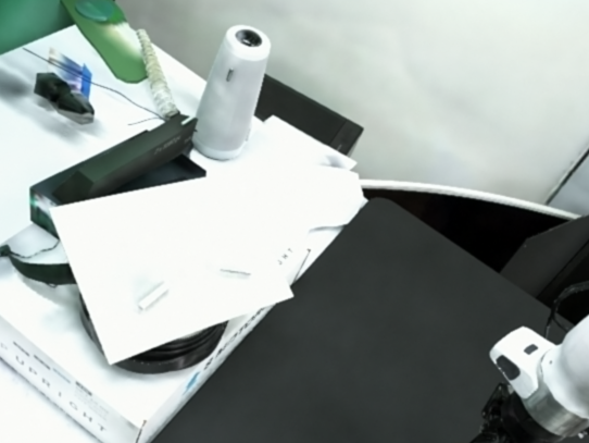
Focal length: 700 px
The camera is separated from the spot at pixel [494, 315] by 133 cm.
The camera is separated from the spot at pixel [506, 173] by 214 cm.
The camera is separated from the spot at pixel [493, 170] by 215 cm.
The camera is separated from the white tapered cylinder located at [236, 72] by 126 cm.
